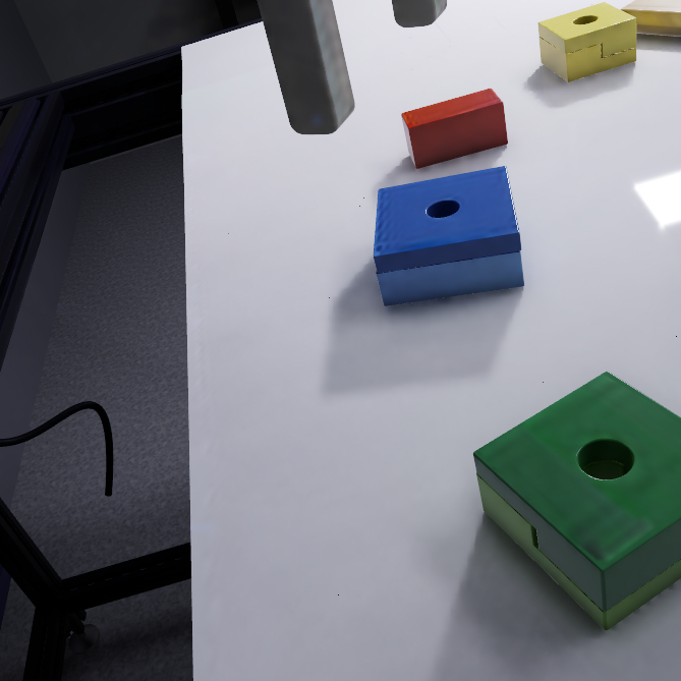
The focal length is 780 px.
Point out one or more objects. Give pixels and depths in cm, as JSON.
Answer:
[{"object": "blue square block", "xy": [468, 208], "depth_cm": 39.0}, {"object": "red block", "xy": [426, 139], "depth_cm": 49.4}, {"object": "light green block", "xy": [522, 529], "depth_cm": 25.6}, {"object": "yellow block", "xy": [564, 31], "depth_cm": 54.9}, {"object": "dark green square block", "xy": [584, 544], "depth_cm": 22.7}]

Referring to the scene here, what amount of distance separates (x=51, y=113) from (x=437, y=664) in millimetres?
763

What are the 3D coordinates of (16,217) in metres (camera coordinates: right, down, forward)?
(-0.268, -0.102, 0.642)

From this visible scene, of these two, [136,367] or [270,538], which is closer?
[270,538]

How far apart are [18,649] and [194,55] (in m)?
1.22

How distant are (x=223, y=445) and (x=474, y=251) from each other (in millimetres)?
147

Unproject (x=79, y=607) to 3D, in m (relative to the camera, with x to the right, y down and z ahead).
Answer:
(-0.471, 0.482, 1.404)

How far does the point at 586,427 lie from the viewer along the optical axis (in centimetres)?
26.1

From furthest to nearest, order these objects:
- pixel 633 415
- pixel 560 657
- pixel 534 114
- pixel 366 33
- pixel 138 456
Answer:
pixel 138 456
pixel 366 33
pixel 534 114
pixel 633 415
pixel 560 657

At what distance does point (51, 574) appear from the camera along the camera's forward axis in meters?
1.39

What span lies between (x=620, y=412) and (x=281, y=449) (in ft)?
0.46

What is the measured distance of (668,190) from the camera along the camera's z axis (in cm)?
41.7

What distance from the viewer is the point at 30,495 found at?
6.106 ft

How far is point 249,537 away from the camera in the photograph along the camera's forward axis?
0.30m

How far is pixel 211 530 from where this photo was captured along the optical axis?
0.30 meters

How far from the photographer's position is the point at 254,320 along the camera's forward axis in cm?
41.4

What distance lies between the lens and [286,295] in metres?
0.42

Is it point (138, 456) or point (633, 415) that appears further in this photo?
point (138, 456)
